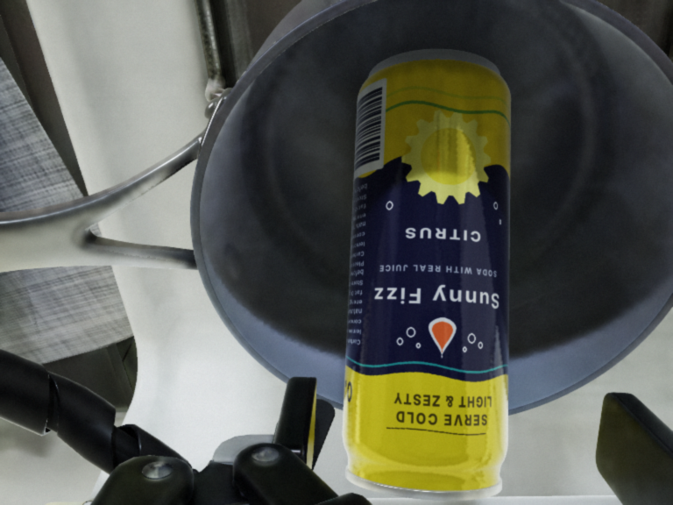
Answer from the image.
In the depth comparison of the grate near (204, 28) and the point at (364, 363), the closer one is the point at (364, 363).
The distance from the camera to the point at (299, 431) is 12.5 cm.
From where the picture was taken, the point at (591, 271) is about 25.3 cm away.
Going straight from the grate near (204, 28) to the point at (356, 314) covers 15.8 cm.
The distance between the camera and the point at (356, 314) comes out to 20.5 cm.
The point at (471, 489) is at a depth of 18.7 cm.
